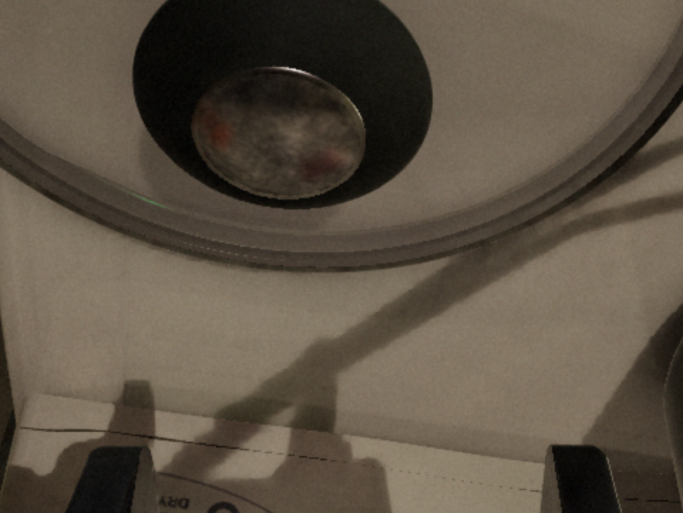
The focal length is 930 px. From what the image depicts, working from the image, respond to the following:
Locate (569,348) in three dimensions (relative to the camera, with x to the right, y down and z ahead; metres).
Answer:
(0.076, 0.030, 0.305)

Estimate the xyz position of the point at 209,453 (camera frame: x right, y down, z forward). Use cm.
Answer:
(-4.6, 6.9, 33.2)

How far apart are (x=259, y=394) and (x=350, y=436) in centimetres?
3.7

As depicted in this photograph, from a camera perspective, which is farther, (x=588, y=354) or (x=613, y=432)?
(x=613, y=432)

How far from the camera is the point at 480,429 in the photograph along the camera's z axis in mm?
345

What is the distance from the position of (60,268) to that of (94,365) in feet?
0.17

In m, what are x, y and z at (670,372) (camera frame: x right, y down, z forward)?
(0.102, 0.036, 0.283)

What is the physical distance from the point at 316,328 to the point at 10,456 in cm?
11.8

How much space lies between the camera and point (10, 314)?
0.30m

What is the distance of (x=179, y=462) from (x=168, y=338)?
0.158 feet

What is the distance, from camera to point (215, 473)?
1.084 ft

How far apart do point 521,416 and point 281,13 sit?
0.22 m

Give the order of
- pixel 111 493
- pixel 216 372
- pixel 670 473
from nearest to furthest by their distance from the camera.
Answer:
pixel 111 493 → pixel 216 372 → pixel 670 473

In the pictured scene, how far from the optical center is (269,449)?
0.34m

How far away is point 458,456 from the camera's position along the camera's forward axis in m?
0.35

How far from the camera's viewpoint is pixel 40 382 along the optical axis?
0.33 m

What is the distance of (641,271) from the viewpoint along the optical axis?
0.899 feet

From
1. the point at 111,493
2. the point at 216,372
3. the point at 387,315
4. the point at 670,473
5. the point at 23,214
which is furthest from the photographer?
the point at 670,473

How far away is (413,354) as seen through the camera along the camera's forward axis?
1.022ft

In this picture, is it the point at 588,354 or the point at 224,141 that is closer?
the point at 224,141

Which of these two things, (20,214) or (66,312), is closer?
(20,214)

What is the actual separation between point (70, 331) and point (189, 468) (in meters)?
0.06

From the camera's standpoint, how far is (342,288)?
288 millimetres
